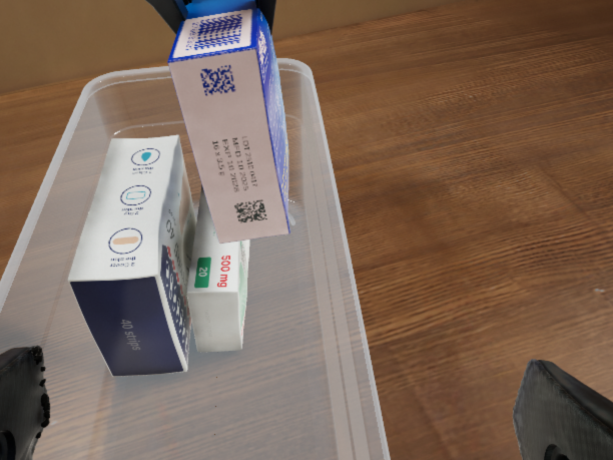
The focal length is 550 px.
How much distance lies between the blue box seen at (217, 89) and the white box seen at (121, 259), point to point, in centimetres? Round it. Straight line: 10 cm.
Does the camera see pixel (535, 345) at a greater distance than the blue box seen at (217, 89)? yes
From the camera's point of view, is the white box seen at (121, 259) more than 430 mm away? no
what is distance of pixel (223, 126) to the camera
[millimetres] Looks like 193 mm.
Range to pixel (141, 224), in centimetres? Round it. Its depth is about 26 cm.
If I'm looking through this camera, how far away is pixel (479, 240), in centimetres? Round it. Somewhere near 35 cm.
